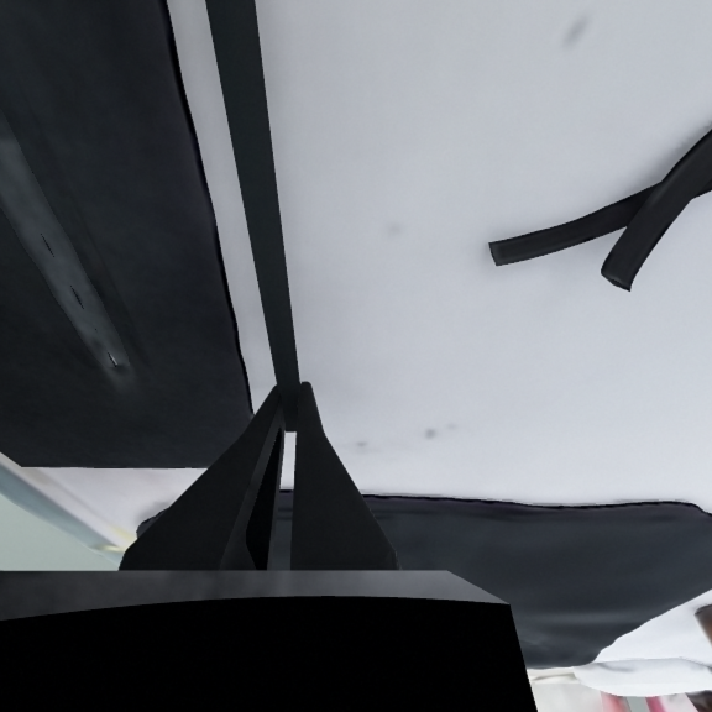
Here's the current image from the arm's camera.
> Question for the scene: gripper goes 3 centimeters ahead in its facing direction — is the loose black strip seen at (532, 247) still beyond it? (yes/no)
no
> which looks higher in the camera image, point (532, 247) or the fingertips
point (532, 247)
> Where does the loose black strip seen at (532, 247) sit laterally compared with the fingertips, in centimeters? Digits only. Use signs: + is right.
7.7
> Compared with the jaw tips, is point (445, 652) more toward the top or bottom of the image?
bottom
